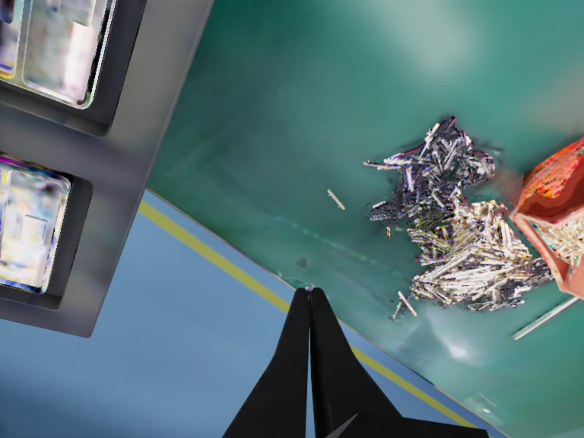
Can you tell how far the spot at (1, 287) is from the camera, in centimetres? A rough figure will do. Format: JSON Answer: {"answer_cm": 22}
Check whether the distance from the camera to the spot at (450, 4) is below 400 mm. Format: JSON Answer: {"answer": true}
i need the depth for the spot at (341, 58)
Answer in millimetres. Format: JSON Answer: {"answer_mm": 296}
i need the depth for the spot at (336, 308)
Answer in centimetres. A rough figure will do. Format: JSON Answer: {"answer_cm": 46}
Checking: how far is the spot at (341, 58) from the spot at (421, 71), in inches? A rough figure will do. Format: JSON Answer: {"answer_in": 2}
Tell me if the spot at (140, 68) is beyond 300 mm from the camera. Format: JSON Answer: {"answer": false}
